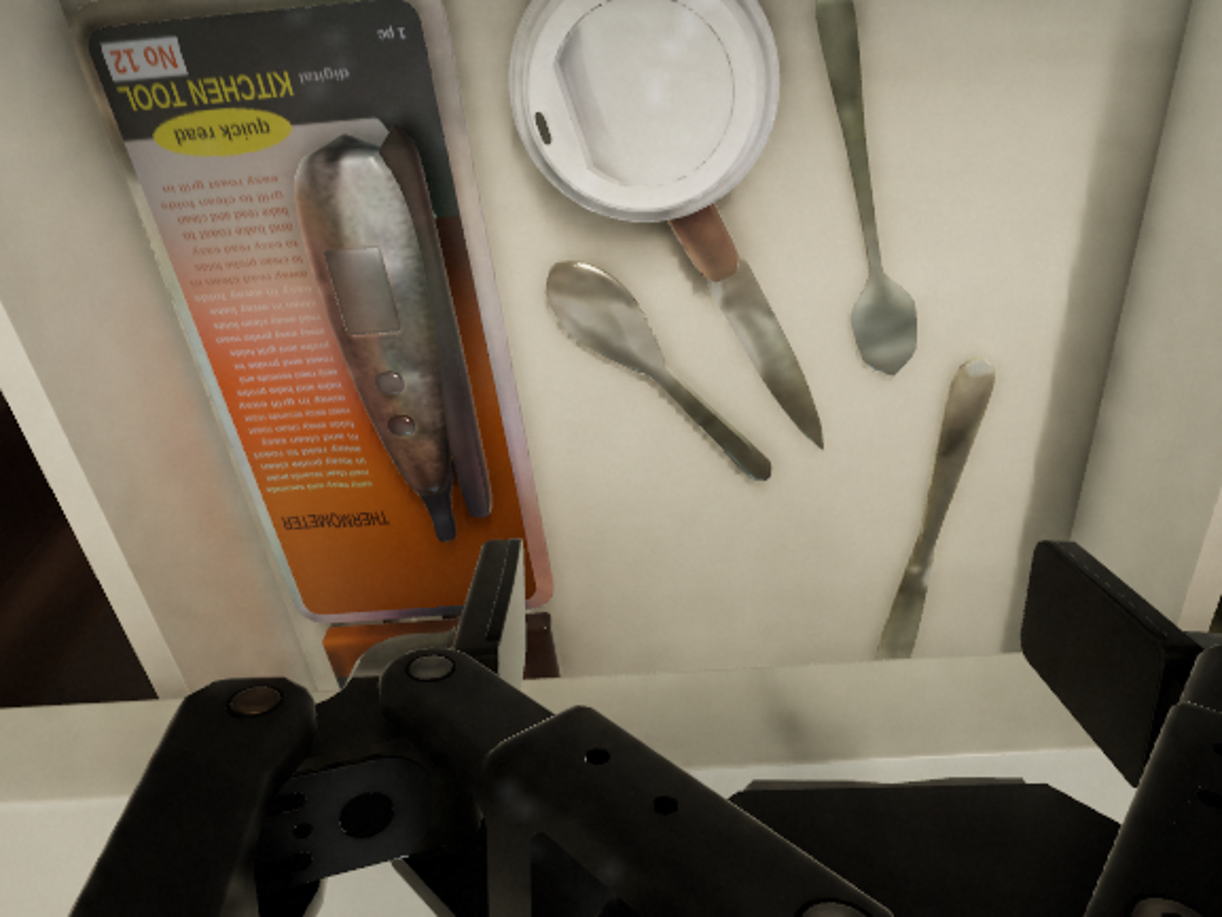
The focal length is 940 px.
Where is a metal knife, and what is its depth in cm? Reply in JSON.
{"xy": [901, 623], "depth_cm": 46.4}
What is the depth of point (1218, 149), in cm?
30.6
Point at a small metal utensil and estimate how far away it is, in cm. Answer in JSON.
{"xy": [873, 310], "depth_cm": 37.3}
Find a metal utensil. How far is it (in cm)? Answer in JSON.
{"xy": [621, 333], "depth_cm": 37.5}
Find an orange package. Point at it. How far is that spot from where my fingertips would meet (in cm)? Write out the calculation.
Where the fingertips would meet: pixel (764, 557), depth ~ 17.1 cm
Orange package: pixel (314, 384), depth ~ 38.6 cm
Ahead = object depth - fingertip depth = 38.6 - 17.1 = 21.5 cm
Right of the fingertips ~ -15.8 cm
Down from the fingertips ~ -3.7 cm
Total distance = sqrt(ahead**2 + right**2 + down**2) = sqrt(21.5**2 + (-15.8)**2 + (-3.7)**2) = 26.9 cm
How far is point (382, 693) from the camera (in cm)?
10.7
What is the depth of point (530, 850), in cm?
8.8
